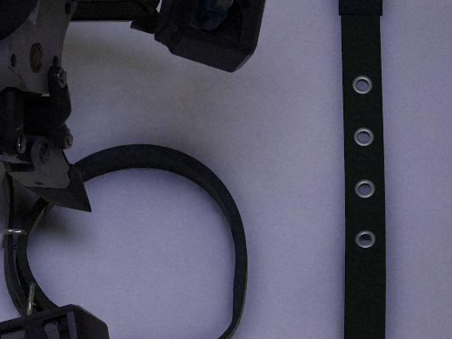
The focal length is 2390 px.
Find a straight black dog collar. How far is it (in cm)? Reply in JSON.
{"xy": [364, 120], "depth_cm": 115.5}
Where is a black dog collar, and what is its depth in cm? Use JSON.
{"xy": [153, 151], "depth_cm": 113.5}
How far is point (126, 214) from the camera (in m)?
1.150
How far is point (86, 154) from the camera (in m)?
1.161
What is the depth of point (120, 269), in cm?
114.1
